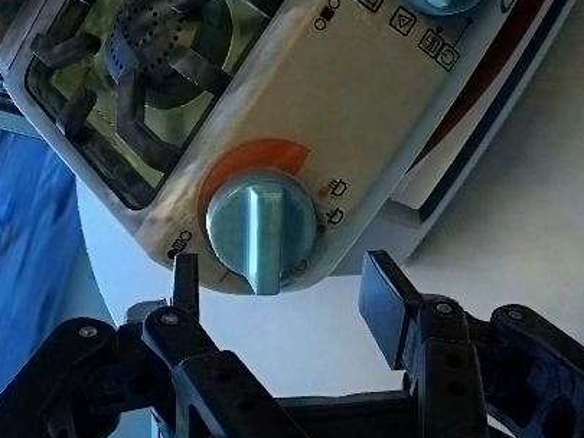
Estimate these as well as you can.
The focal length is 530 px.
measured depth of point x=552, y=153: 468 mm.
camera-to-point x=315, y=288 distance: 567 mm.
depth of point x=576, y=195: 455 mm.
